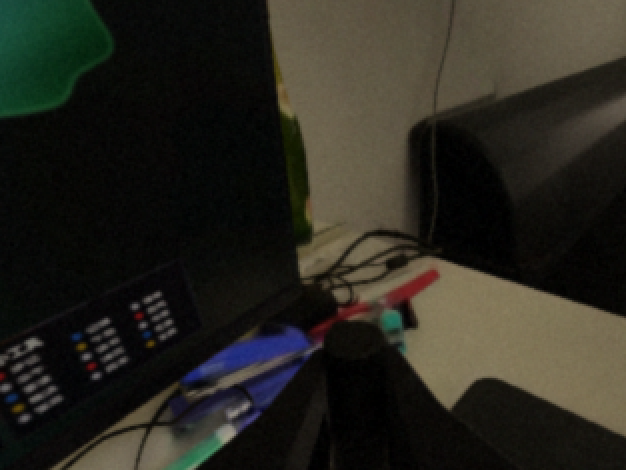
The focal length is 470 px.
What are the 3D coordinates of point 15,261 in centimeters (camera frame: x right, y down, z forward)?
(-13.0, 1.1, 23.2)

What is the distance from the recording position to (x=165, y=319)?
0.976ft

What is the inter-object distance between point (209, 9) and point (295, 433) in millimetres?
256

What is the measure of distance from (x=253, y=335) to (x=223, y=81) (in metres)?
0.212

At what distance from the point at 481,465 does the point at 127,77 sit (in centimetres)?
24.4

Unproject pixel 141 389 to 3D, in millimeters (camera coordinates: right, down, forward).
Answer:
(-99, 91, 297)

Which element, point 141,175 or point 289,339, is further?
point 289,339

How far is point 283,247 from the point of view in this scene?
359 millimetres

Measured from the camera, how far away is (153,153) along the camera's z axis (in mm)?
266

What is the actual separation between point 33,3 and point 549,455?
0.396 metres

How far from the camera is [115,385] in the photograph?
0.284m

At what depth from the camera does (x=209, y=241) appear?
1.009 ft

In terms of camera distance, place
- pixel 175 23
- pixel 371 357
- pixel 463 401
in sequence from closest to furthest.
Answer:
pixel 371 357 < pixel 175 23 < pixel 463 401

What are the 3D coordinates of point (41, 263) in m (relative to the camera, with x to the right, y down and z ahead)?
(-0.123, 0.013, 0.240)

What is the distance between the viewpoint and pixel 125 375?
0.287m

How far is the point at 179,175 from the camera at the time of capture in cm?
28.1

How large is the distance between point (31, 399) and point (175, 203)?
4.62 inches

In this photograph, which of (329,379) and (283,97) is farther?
(283,97)

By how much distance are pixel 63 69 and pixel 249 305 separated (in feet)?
0.606

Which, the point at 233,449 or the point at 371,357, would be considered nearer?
the point at 233,449

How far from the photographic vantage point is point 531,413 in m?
0.354

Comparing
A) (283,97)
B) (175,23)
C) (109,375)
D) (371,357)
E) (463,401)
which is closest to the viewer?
(371,357)

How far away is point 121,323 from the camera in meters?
0.277
